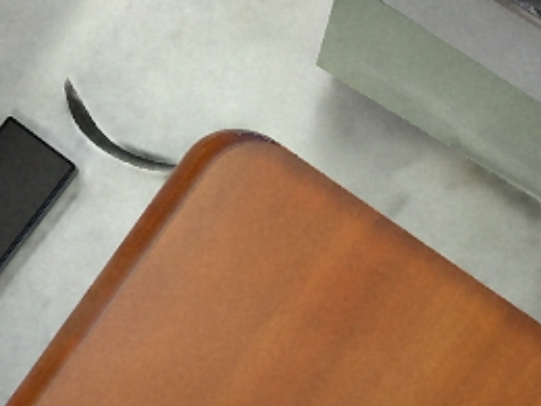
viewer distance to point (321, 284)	10.6 in
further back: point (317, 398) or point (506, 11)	point (506, 11)
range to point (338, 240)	10.7 in
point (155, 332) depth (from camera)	10.5 in
